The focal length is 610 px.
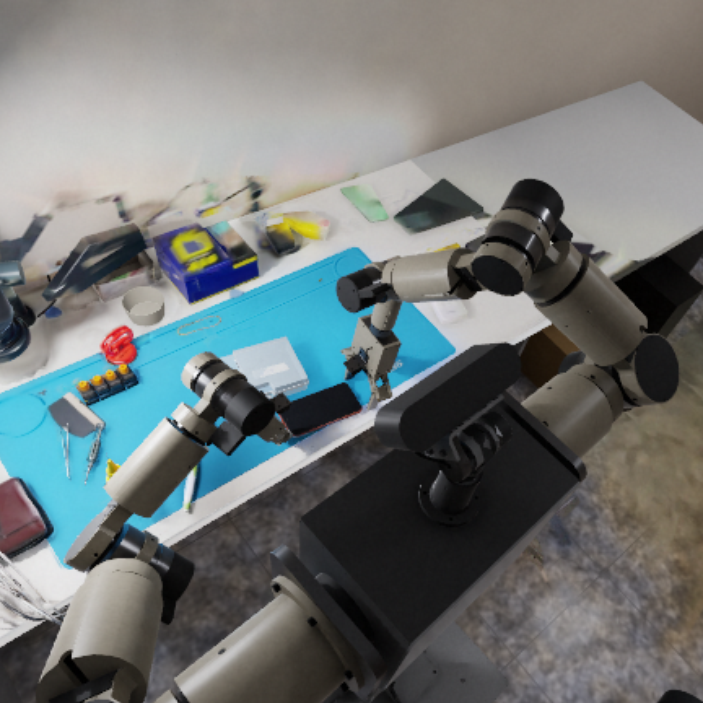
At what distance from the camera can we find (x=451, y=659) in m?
1.450

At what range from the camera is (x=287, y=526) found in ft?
6.487

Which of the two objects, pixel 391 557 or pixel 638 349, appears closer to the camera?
pixel 391 557

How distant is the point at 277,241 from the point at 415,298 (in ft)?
2.117

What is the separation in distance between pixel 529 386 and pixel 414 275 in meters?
1.697

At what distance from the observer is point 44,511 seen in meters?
1.036

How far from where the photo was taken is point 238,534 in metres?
1.953

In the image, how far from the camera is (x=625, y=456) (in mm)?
2225

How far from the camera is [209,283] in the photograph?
1333 mm

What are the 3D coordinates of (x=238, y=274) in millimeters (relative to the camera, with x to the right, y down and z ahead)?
(-221, -152, 1364)

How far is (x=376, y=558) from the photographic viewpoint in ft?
2.017

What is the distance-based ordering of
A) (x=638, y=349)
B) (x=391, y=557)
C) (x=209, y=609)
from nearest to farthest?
(x=391, y=557) → (x=638, y=349) → (x=209, y=609)

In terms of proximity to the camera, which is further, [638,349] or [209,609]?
[209,609]

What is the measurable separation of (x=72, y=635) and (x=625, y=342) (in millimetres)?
745

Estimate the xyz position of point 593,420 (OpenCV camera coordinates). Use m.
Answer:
(0.350, 0.100, 0.817)

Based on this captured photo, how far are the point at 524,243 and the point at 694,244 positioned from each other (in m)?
1.856

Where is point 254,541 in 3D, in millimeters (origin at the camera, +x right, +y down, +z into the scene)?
(-290, 613, 1941)

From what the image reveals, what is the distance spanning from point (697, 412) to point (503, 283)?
2088 mm

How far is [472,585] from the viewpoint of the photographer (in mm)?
601

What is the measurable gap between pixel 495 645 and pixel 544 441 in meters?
1.308

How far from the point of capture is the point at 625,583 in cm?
189.8

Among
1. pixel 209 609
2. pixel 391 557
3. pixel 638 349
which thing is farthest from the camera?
pixel 209 609
